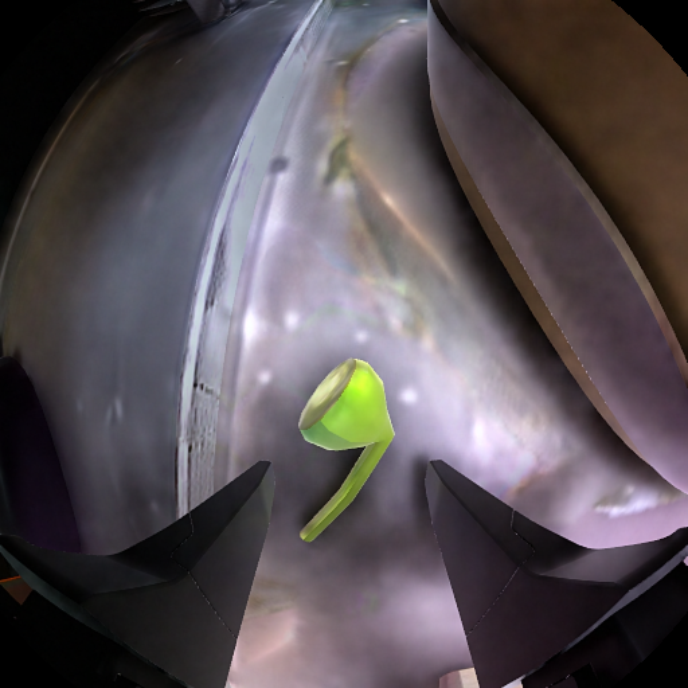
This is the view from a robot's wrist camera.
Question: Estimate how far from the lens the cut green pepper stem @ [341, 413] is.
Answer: 3.1 in

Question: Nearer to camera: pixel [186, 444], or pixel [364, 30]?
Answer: pixel [186, 444]

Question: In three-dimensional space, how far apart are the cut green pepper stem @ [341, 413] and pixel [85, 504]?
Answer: 6.1 in

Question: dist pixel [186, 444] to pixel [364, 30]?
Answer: 11.1 in

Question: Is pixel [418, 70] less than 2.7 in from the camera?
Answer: no

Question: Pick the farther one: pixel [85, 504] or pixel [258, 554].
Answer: pixel [85, 504]

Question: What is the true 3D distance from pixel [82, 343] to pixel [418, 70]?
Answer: 9.3 in

